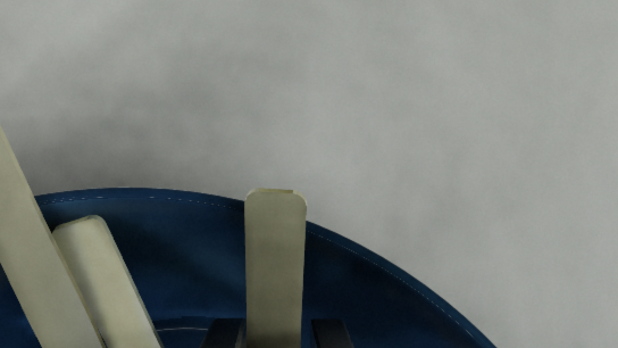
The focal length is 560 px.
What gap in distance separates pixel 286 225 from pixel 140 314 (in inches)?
1.33

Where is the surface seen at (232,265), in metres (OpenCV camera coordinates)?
(-0.016, 0.019, 0.118)

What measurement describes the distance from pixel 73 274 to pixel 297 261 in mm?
41

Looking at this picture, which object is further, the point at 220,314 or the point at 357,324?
the point at 220,314

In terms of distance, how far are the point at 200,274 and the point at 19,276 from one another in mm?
39

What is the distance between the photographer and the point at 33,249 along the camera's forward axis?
0.310 ft

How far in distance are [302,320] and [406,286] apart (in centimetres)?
4.4

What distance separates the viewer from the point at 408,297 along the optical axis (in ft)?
0.323

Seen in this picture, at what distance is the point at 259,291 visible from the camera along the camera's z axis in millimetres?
98

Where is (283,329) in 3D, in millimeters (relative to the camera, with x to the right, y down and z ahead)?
(-5, 27, 99)

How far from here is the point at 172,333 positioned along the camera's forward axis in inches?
6.10

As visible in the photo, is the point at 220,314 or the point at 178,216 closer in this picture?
the point at 178,216

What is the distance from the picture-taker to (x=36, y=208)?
93 mm

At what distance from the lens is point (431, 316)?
0.099 m

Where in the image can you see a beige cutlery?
(283, 209)

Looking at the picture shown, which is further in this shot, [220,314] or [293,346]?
[220,314]

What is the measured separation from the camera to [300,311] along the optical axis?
0.098 m

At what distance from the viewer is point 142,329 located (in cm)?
10.4
